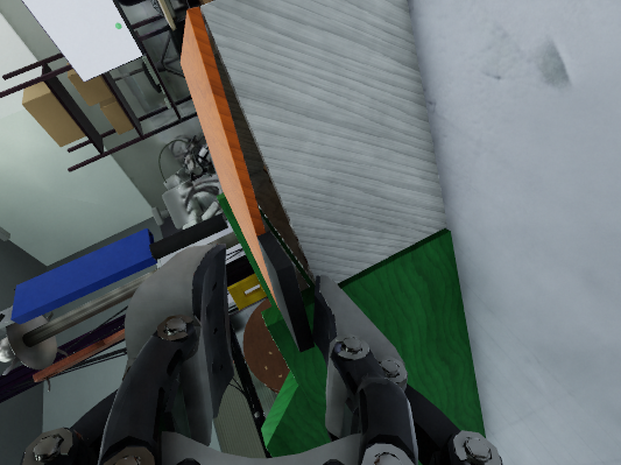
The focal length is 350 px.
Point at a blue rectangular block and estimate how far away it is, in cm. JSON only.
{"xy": [112, 260], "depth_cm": 41.3}
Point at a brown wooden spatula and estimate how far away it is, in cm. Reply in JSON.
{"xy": [91, 349], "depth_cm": 42.8}
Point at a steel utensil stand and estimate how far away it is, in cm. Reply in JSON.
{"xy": [27, 345], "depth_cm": 43.6}
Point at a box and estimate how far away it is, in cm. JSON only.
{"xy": [313, 120], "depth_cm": 12.7}
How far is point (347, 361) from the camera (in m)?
0.084
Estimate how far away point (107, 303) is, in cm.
44.7
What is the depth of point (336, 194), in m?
0.140
